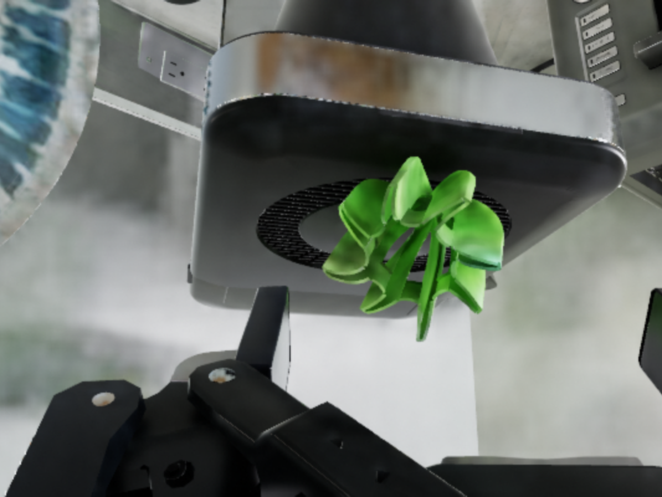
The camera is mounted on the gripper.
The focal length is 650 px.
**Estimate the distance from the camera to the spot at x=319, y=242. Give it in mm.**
322 mm

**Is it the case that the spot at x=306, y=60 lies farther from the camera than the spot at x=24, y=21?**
No

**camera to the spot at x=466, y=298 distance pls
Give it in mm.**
219 mm

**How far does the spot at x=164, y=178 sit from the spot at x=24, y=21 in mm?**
215 mm

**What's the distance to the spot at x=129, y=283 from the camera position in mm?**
615 mm

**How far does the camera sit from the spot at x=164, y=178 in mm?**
669 mm

